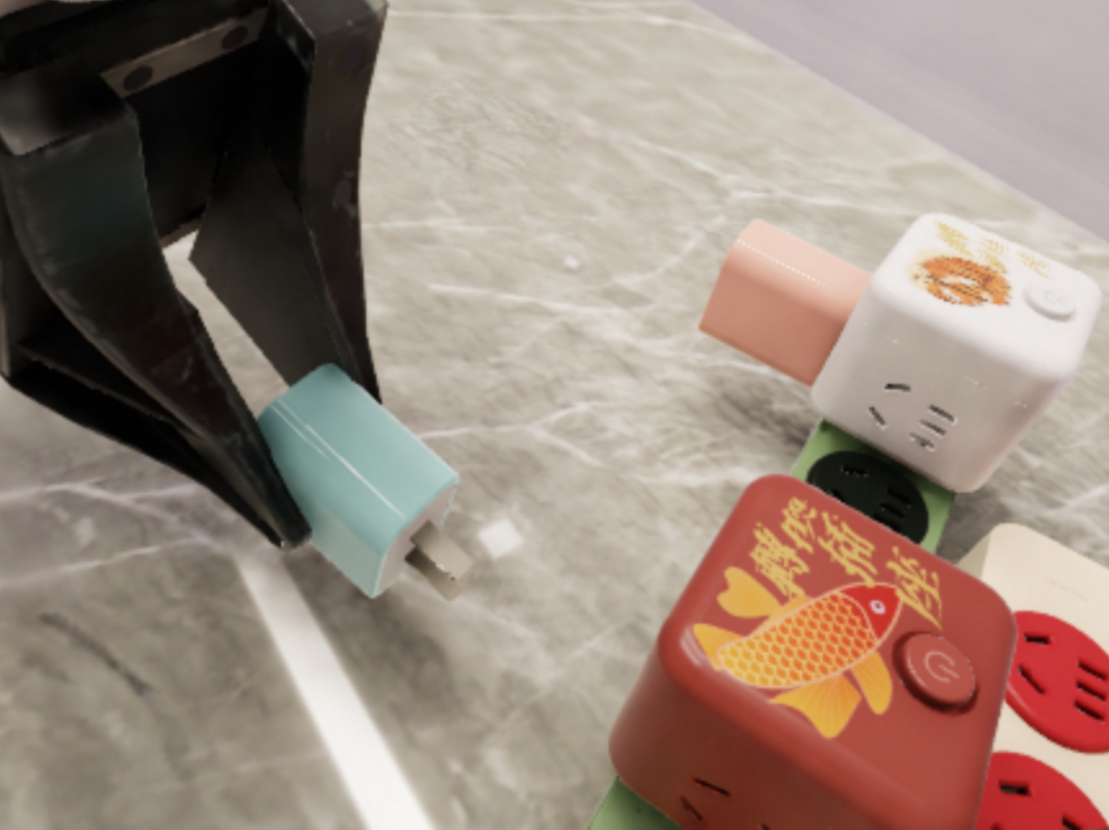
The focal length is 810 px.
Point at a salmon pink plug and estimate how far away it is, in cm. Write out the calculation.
Position in the image: (746, 310)
Edges: (720, 270), (842, 332)
Size in the image = √((842 - 720)² + (332 - 270)²) = 137 px
Real size ≈ 4.3 cm
Distance = focal length · real size / size in the image = 810 · 4.3 / 137 = 25.4 cm
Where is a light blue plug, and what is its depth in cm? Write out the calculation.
Position in the image: (367, 496)
Edges: (271, 403), (466, 585)
Size in the image = √((466 - 271)² + (585 - 403)²) = 267 px
Real size ≈ 6.1 cm
Distance = focal length · real size / size in the image = 810 · 6.1 / 267 = 18.5 cm
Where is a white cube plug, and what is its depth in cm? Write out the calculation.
Position in the image: (968, 292)
Edges: (900, 461), (1016, 245)
Size in the image = √((1016 - 900)² + (461 - 245)²) = 245 px
Real size ≈ 7.5 cm
Distance = focal length · real size / size in the image = 810 · 7.5 / 245 = 24.8 cm
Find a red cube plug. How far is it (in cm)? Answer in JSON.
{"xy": [880, 697], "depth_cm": 14.0}
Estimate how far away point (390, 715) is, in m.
0.215
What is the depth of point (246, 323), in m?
0.219
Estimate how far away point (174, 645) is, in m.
0.221
